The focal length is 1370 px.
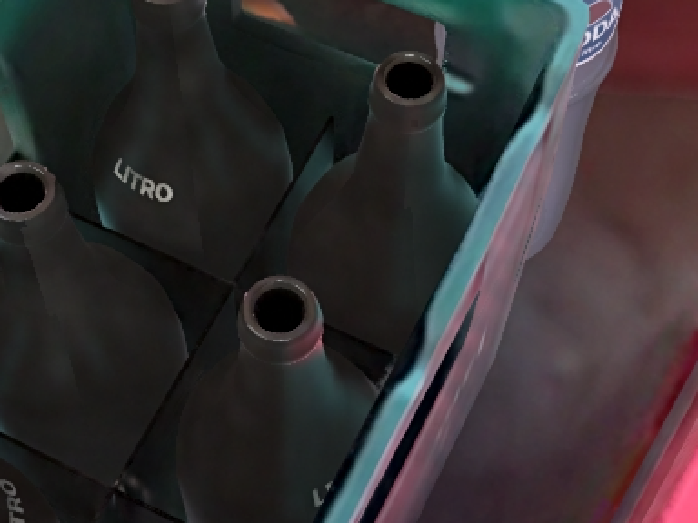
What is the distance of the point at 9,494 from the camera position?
1.687 ft

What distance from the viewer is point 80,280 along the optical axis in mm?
507

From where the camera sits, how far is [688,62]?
0.816 metres

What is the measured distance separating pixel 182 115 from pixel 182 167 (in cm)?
2.6

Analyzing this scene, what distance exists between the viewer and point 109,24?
587mm

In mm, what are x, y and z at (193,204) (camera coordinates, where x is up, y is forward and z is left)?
(24, 583, 66)

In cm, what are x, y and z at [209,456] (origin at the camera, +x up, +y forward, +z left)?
(-7.5, 52.1, 5.3)

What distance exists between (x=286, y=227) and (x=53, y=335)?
143 mm

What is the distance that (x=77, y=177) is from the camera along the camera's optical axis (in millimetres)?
618

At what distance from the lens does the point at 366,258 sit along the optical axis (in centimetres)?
55.6

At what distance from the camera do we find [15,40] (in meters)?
0.514

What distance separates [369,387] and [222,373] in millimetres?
61

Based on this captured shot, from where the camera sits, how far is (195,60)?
1.760 feet

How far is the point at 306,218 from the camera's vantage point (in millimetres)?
581

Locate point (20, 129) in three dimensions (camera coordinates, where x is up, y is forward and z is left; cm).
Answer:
(5.3, 55.0, 13.2)

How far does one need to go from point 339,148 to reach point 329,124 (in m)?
0.025
